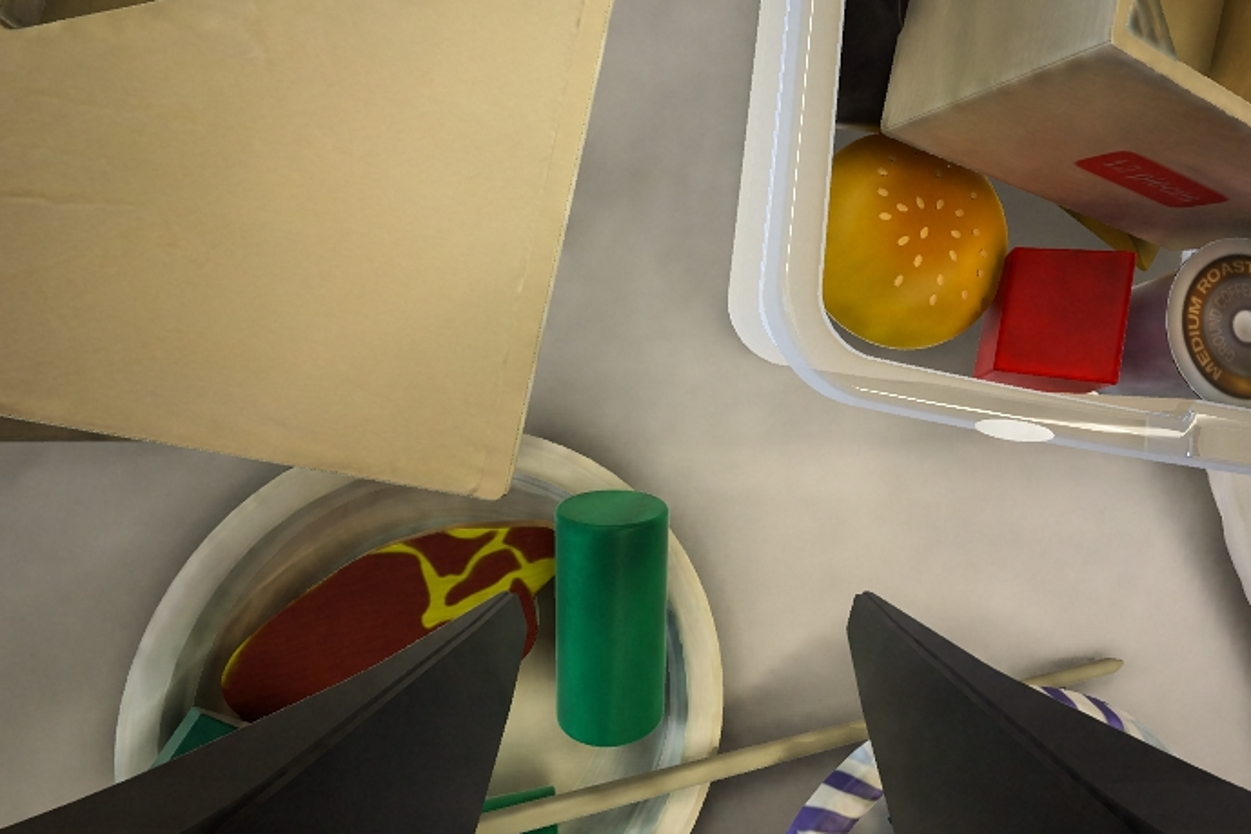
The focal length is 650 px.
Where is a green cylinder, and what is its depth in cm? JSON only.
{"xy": [634, 527], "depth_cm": 15.7}
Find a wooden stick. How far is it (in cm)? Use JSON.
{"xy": [659, 778], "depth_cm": 17.2}
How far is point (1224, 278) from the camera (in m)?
0.182
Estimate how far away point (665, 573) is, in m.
0.168
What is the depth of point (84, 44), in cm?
6.5
